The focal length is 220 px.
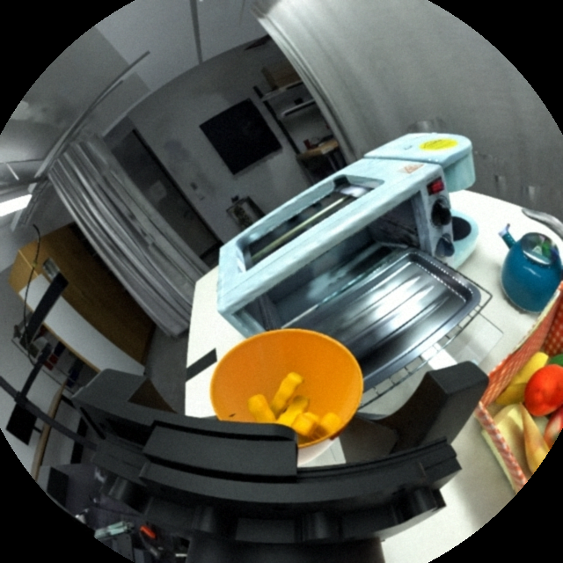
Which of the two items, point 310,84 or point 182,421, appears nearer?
point 182,421

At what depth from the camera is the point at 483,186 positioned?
0.64 metres

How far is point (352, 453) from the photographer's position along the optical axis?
0.09 m

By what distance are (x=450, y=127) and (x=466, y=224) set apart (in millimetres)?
818

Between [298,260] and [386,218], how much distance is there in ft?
0.66

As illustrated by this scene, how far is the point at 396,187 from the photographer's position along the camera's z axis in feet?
0.66

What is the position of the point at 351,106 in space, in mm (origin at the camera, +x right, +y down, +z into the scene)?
(478, -1192, 1105)

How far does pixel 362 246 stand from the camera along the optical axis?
41.6cm

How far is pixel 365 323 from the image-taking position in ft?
0.78

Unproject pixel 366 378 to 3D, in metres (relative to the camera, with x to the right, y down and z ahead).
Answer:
(0.083, 0.095, 0.188)

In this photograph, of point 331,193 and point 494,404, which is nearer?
point 494,404

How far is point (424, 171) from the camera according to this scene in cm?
19.6

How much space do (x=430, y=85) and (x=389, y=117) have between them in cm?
38.9

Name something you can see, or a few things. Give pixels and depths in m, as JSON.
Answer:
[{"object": "yellow fry", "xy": [262, 415], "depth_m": 0.124}, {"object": "teal kettle", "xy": [521, 273], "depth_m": 0.168}, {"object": "kettle lid", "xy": [523, 243], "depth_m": 0.166}, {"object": "metal baking tray", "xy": [390, 312], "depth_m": 0.225}]

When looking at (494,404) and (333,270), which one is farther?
(333,270)

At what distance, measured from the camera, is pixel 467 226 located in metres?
0.29

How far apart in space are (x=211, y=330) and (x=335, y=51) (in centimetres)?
160.8

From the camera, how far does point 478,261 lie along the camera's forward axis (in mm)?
279
